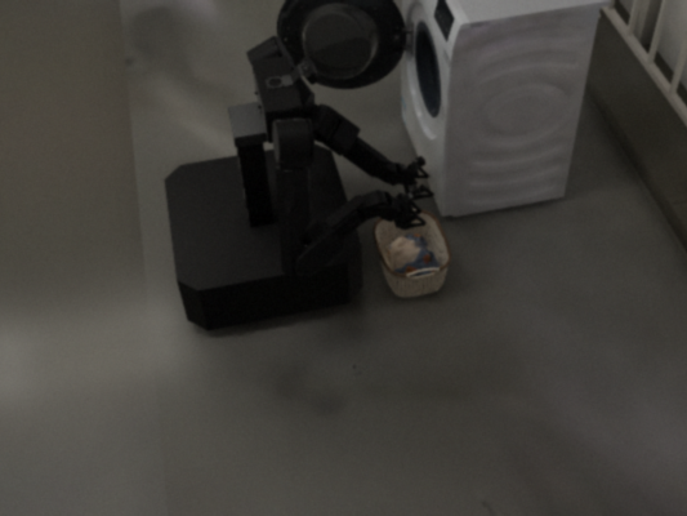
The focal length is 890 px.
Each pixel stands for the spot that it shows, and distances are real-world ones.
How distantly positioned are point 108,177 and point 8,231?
0.436 m

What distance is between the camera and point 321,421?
9.052ft

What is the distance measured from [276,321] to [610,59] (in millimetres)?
1903

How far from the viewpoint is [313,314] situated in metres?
3.042

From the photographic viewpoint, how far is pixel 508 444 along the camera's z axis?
2680 millimetres

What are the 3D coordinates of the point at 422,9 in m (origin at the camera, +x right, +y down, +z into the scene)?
(0.271, -0.855, 3.061)

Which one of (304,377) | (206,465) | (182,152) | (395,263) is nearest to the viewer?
(206,465)

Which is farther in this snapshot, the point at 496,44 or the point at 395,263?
the point at 395,263

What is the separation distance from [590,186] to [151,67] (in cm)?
200.3

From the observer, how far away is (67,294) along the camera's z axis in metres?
3.141

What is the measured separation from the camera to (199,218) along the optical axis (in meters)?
3.016

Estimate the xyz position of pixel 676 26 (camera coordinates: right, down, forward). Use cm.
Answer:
(139.5, -97.0, 371.4)

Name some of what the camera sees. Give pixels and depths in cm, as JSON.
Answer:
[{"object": "clothes", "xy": [397, 256], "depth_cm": 307.5}]

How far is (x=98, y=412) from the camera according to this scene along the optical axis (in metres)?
2.813

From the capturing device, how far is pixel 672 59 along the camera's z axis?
379.4 cm

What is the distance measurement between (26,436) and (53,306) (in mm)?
517

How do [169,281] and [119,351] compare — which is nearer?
[119,351]

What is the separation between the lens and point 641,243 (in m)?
3.202
